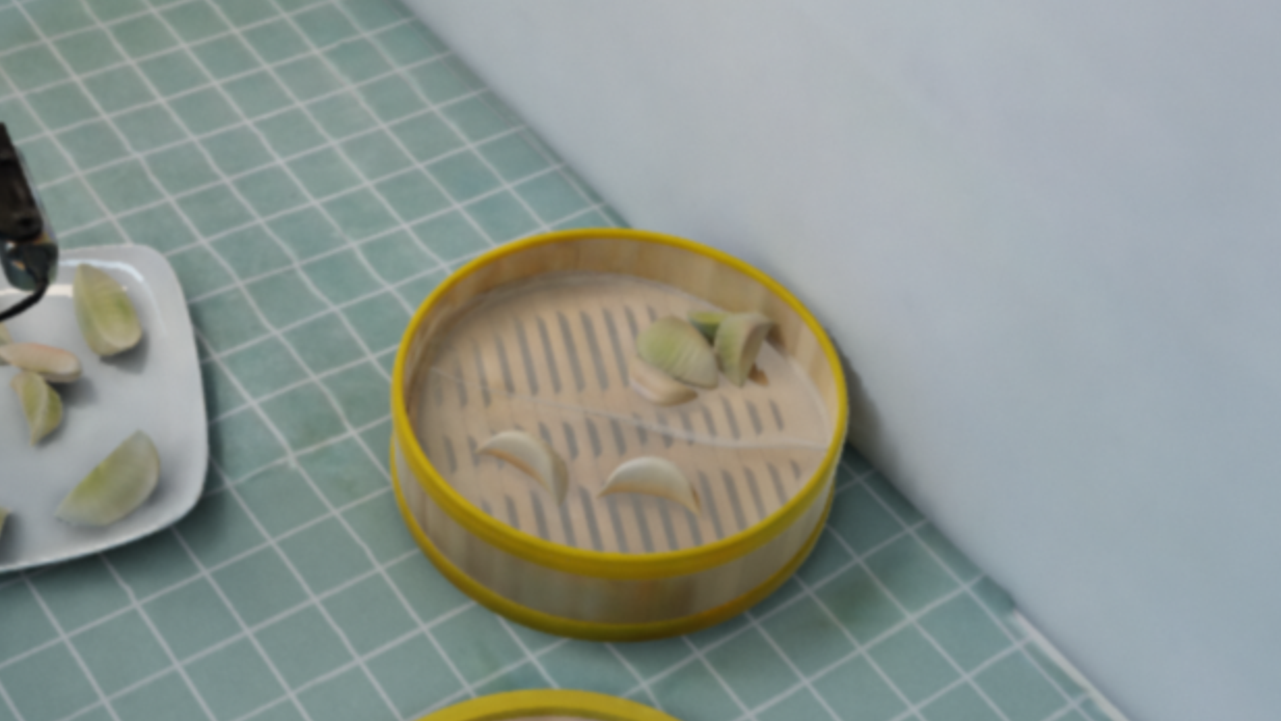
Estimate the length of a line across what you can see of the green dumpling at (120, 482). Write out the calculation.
Physical size ~ 5.7 cm
Opposite edges: (78, 525), (155, 448)
Size in the image = sqrt((155 - 78)**2 + (525 - 448)**2) = 109 px
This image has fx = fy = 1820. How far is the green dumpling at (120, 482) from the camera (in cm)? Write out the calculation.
Distance from the camera = focal length * physical size / size in the image = 1820 * 5.7 / 109 = 95.2 cm
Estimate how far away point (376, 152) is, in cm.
123.4
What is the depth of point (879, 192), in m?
0.992
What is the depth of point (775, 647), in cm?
101.1
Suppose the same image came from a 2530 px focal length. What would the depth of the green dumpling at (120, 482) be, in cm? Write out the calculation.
Distance from the camera = focal length * physical size / size in the image = 2530 * 5.7 / 109 = 132.3 cm
